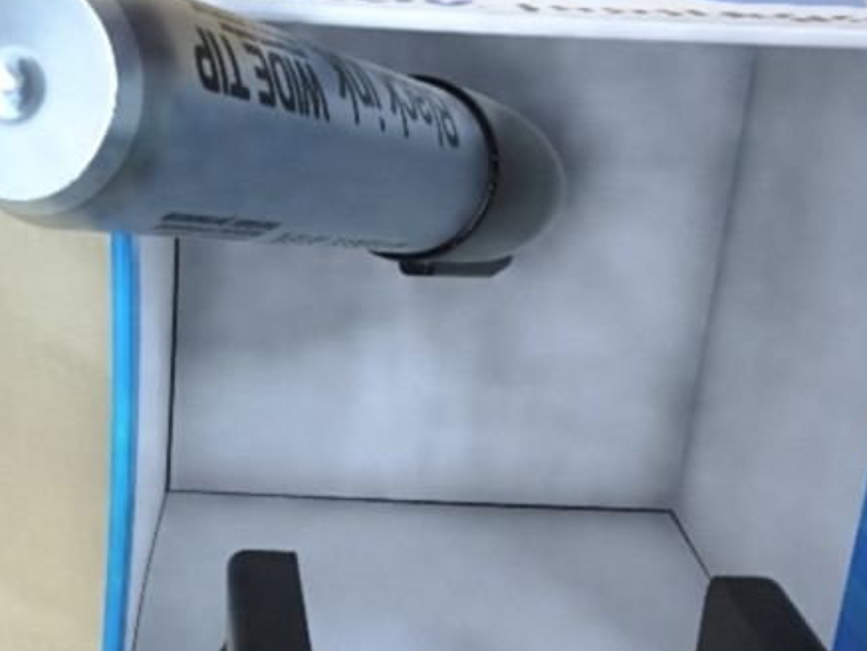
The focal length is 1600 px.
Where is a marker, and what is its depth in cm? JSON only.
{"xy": [191, 155], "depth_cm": 12.7}
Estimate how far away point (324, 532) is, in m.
0.256
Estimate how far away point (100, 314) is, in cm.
26.0
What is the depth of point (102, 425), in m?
0.268
